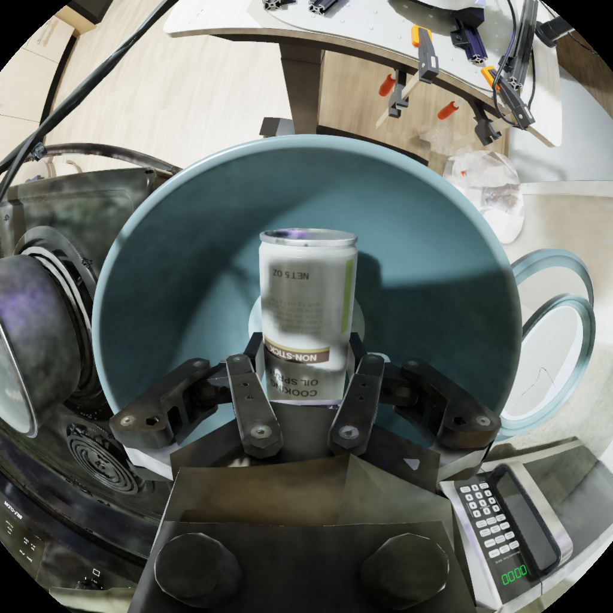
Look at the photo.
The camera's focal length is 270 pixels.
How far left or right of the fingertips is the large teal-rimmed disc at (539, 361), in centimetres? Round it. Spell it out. Right thirty-one centimetres
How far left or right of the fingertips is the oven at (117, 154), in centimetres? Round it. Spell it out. Left twenty-two centimetres
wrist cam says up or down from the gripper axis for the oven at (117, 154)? Up
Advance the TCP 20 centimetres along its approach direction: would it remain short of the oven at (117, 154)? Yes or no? No
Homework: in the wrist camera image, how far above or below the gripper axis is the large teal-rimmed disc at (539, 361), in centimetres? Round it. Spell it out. Down seven centimetres
